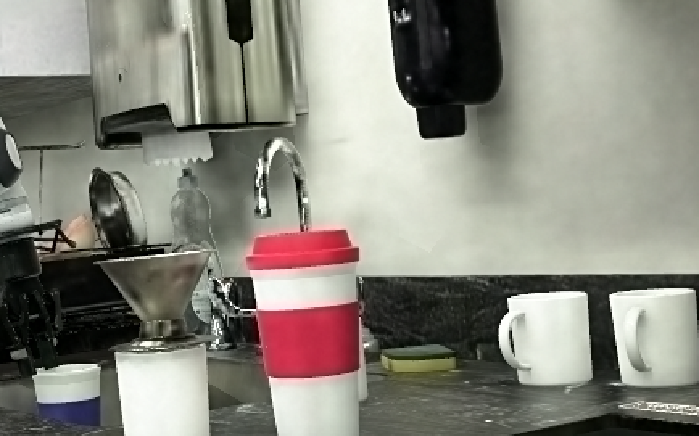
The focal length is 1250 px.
So which is further, the white travel cup at (311, 403) or the white mug at (556, 320)? Format: JSON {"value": "white mug"}
How far away does the silver metal coffee dripper at (155, 279) sit from the point where this was shot, in m? Format: JSON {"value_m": 1.06}
camera to the point at (530, 377) distance pls
(Unit: m) Format: JSON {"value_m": 1.32}
What is the distance between the white mug at (556, 320) and the silver metal coffee dripper at (155, 279), measured point to point, in m? Format: JSON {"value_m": 0.45}
So how far away from us is the point at (564, 417) in this picture, in m? Format: JSON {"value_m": 1.13}
